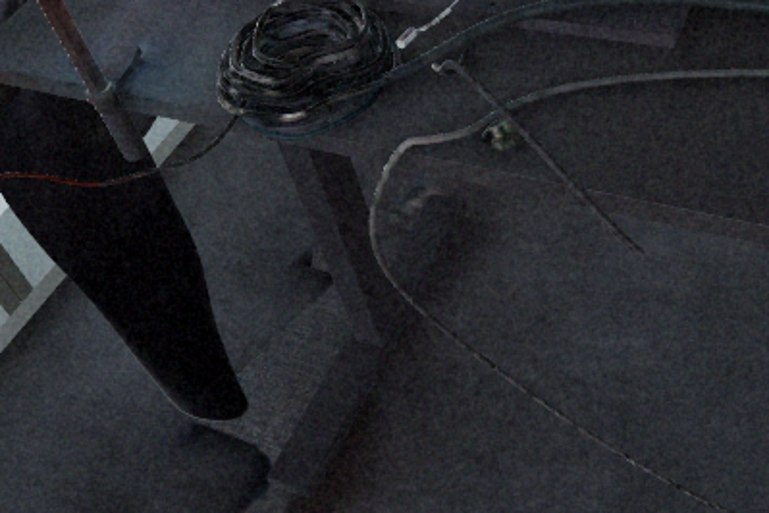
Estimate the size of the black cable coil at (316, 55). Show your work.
Actual size ~ 14.8 cm
Opposite edges: (247, 125), (365, 7)
Size in the image = sqrt((365 - 247)**2 + (125 - 7)**2) = 167 px
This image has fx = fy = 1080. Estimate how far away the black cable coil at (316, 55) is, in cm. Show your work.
Depth = focal length * actual size / size in the image = 1080 * 14.8 / 167 = 95.7 cm
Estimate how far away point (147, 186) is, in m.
1.336
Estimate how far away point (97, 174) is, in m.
1.267
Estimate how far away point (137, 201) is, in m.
1.325
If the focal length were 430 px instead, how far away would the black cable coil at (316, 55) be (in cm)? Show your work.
Depth = focal length * actual size / size in the image = 430 * 14.8 / 167 = 38.1 cm
